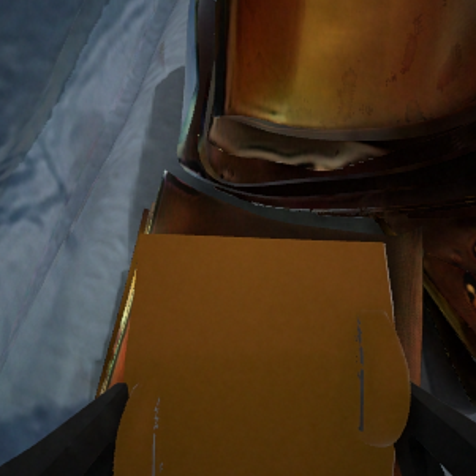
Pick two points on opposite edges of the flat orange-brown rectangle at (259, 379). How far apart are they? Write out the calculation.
True span ~ 7.6 cm
Opposite edges: (123, 374), (409, 385)
Apparent span = sqrt((409 - 123)**2 + (385 - 374)**2) = 286 px
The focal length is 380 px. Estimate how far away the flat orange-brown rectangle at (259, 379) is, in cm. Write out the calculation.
Distance from the camera = focal length * true span / apparent span = 380 * 7.6 / 286 = 10.1 cm
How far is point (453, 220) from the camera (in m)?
0.19
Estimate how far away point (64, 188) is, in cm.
25.3
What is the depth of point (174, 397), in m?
0.11
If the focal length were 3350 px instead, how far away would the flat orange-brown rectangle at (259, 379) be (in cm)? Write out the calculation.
Distance from the camera = focal length * true span / apparent span = 3350 * 7.6 / 286 = 89.0 cm
